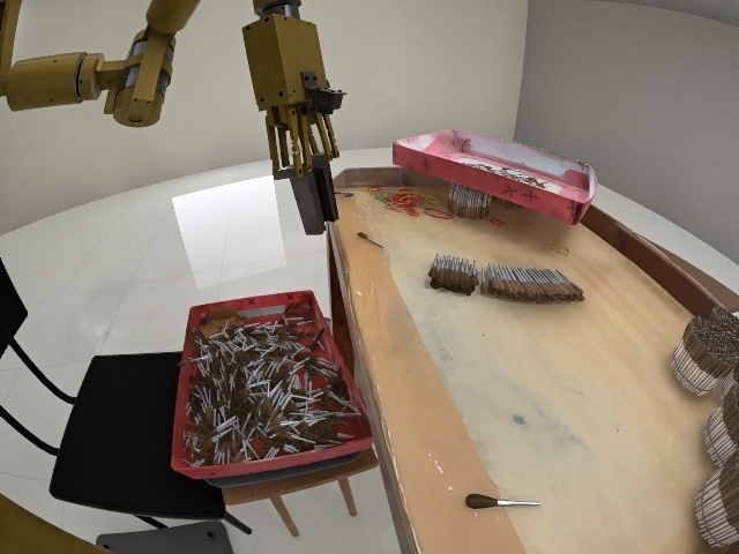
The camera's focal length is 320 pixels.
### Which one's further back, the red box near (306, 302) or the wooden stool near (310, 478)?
The red box, by depth.

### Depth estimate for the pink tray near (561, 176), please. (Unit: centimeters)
About 52.2 cm.

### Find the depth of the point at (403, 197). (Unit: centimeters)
It's about 51.3 cm away.

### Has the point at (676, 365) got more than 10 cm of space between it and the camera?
yes

